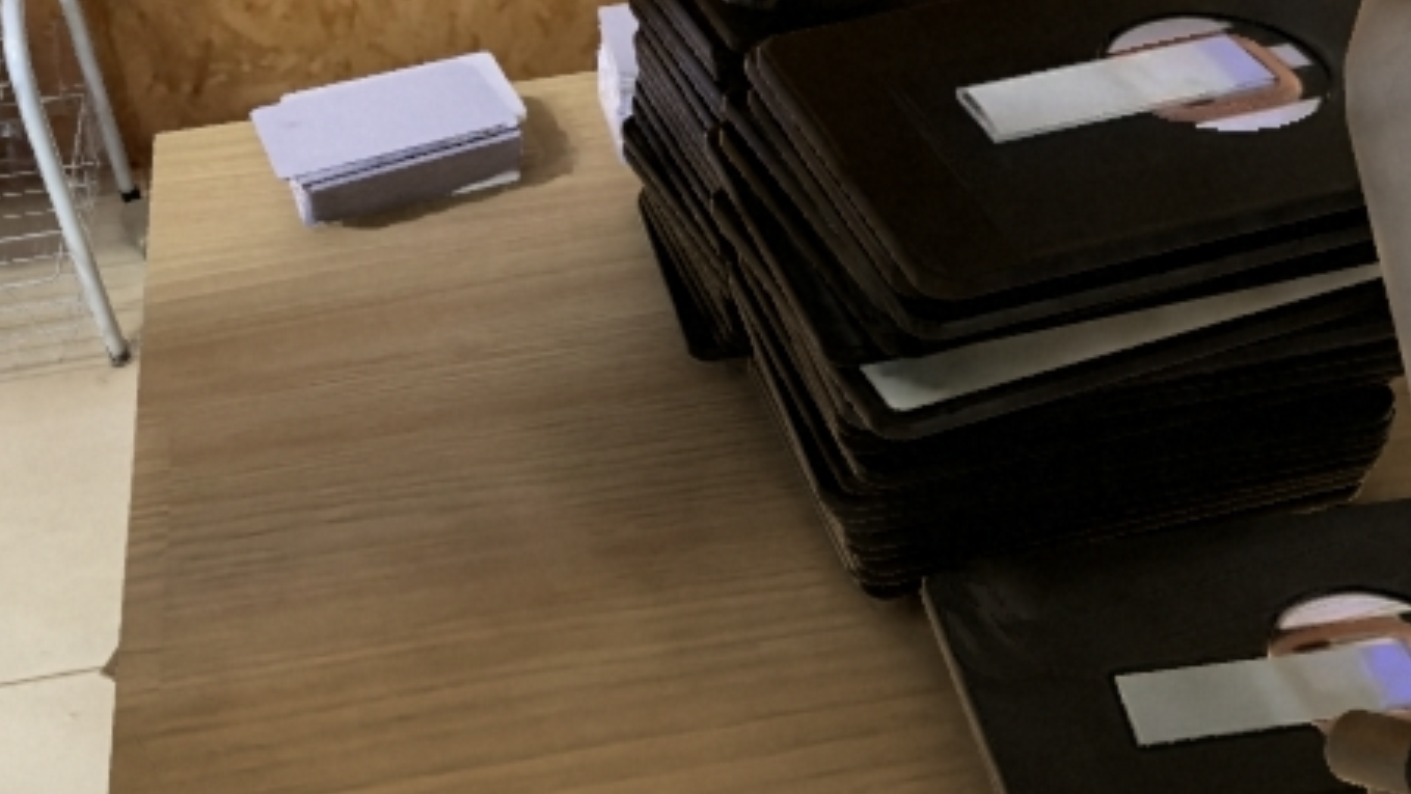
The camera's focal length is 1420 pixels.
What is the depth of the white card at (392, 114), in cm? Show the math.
True size ≈ 8.5 cm
Endpoints: (265, 146), (482, 92)
Size in the image = √((482 − 265)² + (146 − 92)²) = 224 px
Depth = focal length × true size / size in the image = 1420 × 8.5 / 224 = 53.9 cm
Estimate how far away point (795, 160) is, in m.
0.34
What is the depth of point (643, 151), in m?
0.47
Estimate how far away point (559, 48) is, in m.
1.94
